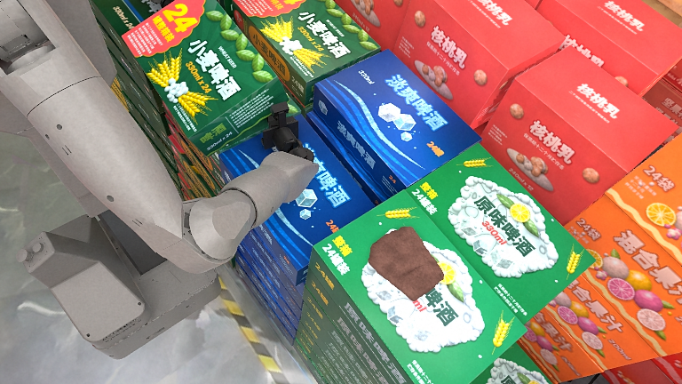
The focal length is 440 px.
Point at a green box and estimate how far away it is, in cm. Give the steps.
Location: (408, 335)
Edge pixels: (345, 225), (477, 376)
Apparent size = √((477 − 345)² + (376 − 225)²) = 201 px
Real size ≈ 40.6 cm
Depth = focal length × real size / apparent size = 440 × 40.6 / 201 = 88.9 cm
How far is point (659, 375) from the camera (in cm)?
165.7
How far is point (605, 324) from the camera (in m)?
1.286
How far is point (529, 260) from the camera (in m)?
1.026
